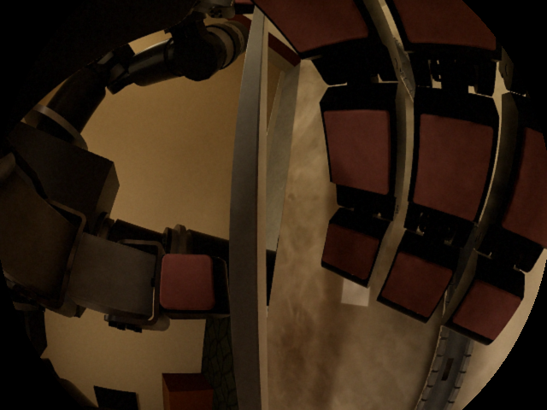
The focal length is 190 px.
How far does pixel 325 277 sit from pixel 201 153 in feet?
5.870

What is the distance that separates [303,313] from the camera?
0.178 metres

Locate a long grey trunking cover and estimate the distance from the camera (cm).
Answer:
[246,360], 4.6 cm

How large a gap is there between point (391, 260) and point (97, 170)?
43.6 centimetres

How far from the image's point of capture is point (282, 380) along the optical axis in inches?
6.18

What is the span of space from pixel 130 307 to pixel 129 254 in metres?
0.022

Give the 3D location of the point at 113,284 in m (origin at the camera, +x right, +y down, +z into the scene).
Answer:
(-0.059, 0.029, 0.049)

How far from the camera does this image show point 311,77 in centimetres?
32.1

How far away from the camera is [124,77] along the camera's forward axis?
1.076 feet

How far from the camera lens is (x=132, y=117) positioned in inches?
50.30

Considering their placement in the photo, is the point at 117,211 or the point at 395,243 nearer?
the point at 395,243

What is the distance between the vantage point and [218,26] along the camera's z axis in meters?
0.236

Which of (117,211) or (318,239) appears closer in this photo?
(318,239)

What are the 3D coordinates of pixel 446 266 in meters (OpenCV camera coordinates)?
(0.061, 0.022, 0.046)

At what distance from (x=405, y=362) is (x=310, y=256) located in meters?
0.144

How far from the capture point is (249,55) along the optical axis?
0.238 ft

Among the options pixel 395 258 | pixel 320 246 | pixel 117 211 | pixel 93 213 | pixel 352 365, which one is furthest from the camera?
pixel 117 211

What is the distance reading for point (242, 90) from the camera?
0.220ft
